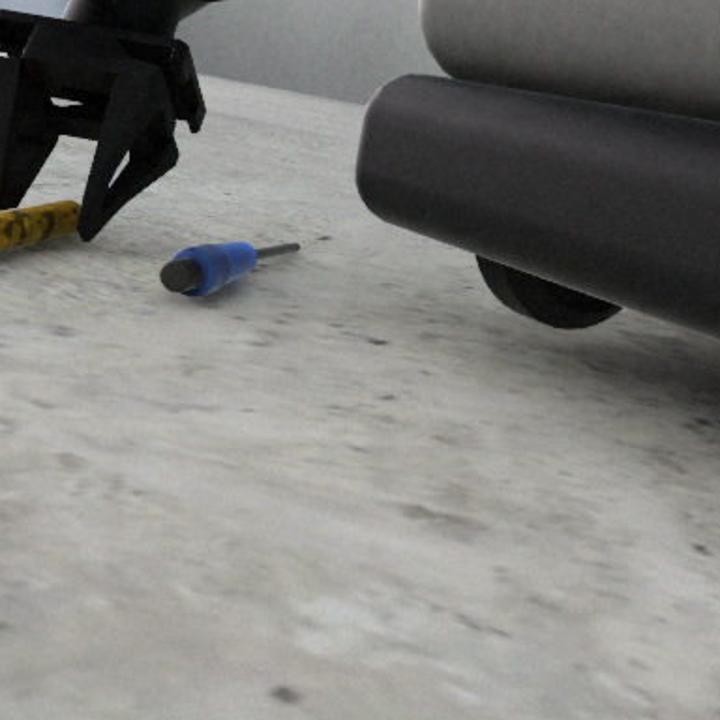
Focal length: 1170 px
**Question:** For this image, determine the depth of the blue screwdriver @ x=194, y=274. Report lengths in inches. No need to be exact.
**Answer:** Around 20 in

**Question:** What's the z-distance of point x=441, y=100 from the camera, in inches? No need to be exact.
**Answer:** Around 19 in

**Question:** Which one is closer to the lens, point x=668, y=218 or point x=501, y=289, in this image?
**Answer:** Point x=668, y=218

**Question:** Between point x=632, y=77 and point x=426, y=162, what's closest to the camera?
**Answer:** Point x=632, y=77

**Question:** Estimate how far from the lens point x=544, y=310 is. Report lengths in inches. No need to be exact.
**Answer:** Around 20 in

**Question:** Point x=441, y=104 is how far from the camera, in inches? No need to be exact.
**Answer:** Around 19 in

